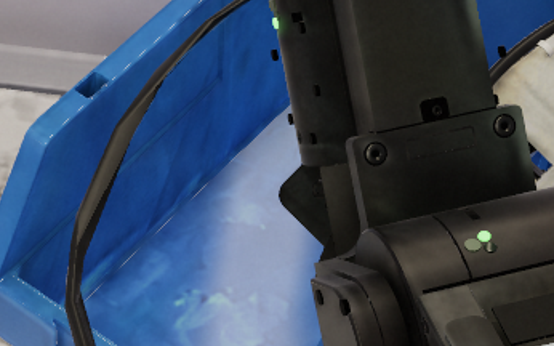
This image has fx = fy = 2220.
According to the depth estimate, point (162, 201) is 93.2cm from the camera.
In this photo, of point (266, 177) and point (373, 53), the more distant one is point (266, 177).
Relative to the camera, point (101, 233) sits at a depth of 90.0cm.
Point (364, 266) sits 59.1cm from the camera.
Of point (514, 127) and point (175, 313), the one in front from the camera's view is point (514, 127).
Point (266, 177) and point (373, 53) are 35.3cm apart.
